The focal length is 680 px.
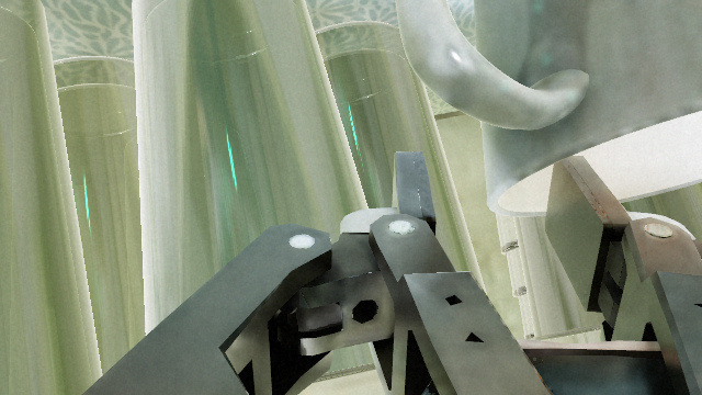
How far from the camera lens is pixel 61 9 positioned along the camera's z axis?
0.753 feet

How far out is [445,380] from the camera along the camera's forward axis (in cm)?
8.6

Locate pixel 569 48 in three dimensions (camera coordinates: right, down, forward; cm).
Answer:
(4.8, -3.2, 14.8)

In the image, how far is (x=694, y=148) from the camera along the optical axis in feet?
0.701

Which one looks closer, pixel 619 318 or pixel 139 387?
pixel 139 387

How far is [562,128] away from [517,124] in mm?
11

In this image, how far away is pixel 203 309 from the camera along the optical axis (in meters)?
0.103

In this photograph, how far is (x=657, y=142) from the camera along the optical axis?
218 mm

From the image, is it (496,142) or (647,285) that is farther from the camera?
(496,142)

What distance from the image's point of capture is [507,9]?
0.545 ft

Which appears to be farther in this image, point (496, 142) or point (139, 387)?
point (496, 142)

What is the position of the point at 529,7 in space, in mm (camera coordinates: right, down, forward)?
(42, -45, 159)

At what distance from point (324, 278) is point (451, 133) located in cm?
30.8

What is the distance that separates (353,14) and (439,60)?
15.0 centimetres

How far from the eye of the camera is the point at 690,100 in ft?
0.430

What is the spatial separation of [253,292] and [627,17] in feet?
0.315

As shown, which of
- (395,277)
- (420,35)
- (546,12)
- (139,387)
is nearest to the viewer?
(139,387)

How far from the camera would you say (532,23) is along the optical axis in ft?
0.516

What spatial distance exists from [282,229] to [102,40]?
164 mm

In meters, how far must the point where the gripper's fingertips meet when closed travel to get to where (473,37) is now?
0.162

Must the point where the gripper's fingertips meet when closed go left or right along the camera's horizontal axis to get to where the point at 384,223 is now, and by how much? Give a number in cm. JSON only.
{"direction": "left", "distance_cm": 2.7}

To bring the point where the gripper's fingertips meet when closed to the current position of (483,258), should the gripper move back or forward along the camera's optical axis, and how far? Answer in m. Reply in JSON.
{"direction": "forward", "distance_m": 0.226}

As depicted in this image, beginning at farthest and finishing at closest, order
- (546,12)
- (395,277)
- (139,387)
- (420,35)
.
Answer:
(546,12)
(420,35)
(395,277)
(139,387)

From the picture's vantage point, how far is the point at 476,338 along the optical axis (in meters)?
0.092

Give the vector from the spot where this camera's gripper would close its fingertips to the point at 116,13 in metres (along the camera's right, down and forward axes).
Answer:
(-0.116, -0.063, 0.065)

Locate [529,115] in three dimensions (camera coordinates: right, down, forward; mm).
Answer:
(36, -17, 139)

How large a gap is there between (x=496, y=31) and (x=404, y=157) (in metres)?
0.040
